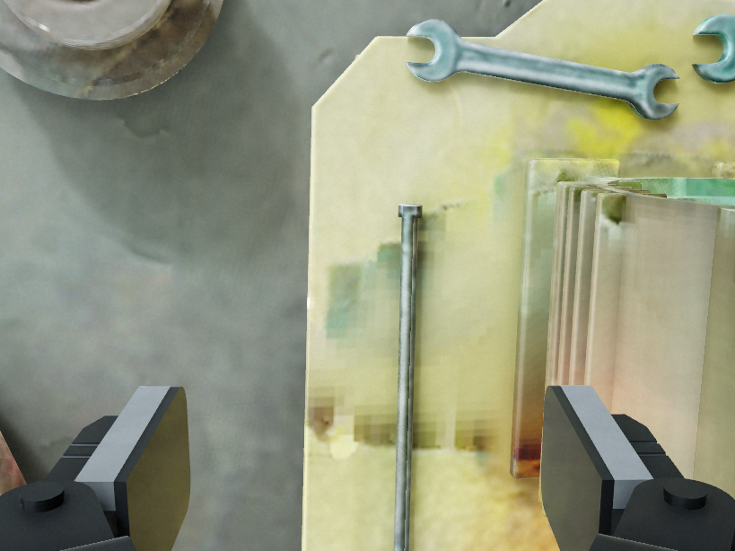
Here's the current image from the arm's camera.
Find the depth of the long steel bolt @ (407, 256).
approximately 32.2 centimetres

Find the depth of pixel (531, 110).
approximately 33.0 centimetres

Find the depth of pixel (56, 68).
approximately 29.8 centimetres

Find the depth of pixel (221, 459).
approximately 37.8 centimetres

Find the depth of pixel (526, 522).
approximately 35.7 centimetres

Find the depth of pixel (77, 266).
approximately 35.3 centimetres

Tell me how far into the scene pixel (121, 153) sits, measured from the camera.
approximately 35.0 centimetres

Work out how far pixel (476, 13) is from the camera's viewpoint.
approximately 37.1 centimetres

